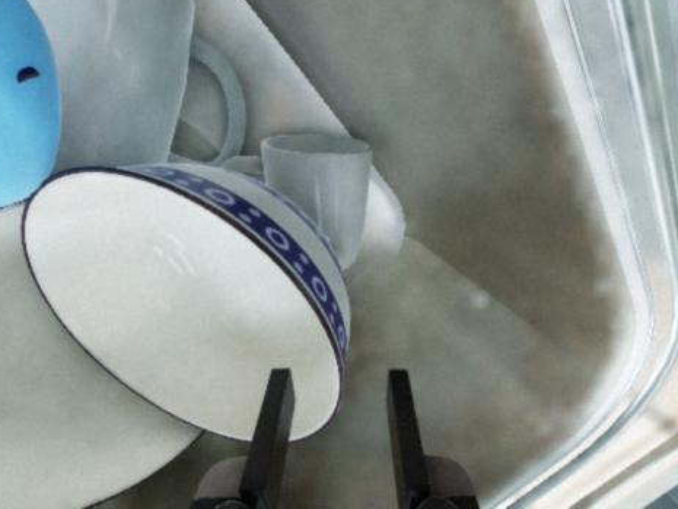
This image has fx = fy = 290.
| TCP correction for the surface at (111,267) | left by 132 millimeters, up by 10 millimeters |
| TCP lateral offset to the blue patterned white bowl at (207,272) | left by 92 millimeters |
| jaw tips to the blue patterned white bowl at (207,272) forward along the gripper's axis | 88 millimeters |
